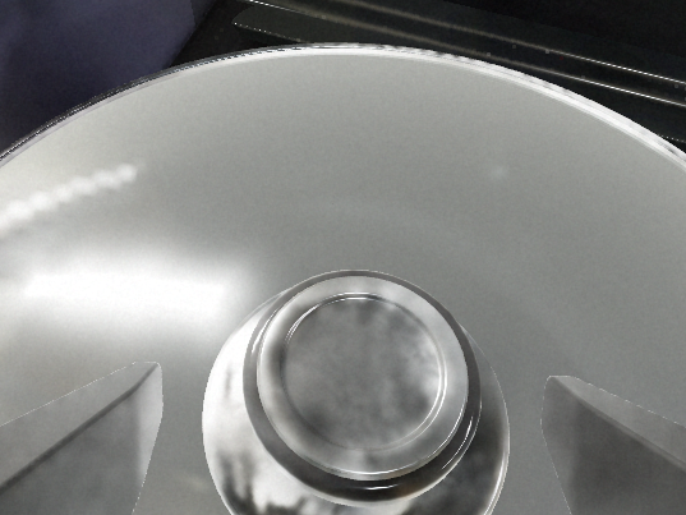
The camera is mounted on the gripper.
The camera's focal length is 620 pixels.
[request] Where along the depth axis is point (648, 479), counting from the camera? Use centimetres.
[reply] 8.2 cm
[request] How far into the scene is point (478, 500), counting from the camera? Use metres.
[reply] 0.119 m
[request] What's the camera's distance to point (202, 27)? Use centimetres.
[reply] 31.2 cm
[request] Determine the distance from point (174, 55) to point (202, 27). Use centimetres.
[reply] 2.2 cm
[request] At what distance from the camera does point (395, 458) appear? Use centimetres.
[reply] 9.9 cm
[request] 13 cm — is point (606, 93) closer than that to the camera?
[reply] No
